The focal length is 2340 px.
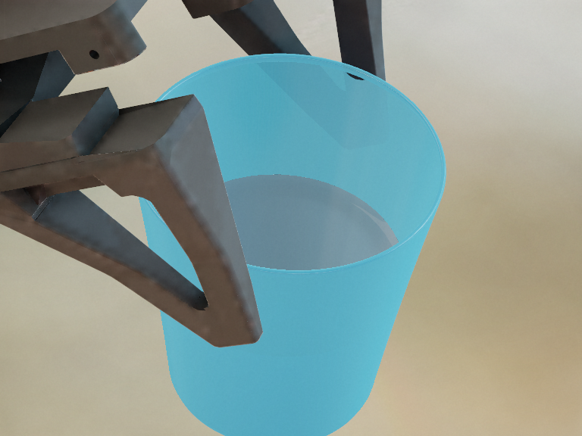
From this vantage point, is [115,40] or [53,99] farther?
[53,99]

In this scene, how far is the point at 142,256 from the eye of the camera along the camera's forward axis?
1.858ft

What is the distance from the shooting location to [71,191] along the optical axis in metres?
0.562

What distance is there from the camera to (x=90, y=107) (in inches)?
20.82

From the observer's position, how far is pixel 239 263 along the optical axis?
555 millimetres

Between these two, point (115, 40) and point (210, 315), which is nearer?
point (115, 40)

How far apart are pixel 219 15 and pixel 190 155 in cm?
10.8

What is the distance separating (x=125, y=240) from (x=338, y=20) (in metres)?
0.086

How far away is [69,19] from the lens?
0.514 metres

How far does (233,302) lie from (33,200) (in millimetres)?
54

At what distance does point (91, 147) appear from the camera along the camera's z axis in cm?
52.6

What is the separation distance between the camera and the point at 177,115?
518 millimetres

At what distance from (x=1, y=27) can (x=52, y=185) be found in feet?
0.133

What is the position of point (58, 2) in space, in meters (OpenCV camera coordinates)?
(-0.052, -0.048, 0.526)

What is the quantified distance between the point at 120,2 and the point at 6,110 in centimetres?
5.2

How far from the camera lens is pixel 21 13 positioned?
0.533m

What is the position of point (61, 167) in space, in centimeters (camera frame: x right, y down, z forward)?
(-5.2, -1.1, 52.7)

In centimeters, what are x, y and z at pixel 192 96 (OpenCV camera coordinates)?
(-2.2, -2.7, 52.2)

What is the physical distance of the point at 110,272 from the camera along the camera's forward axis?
0.568 m

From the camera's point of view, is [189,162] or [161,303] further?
[161,303]
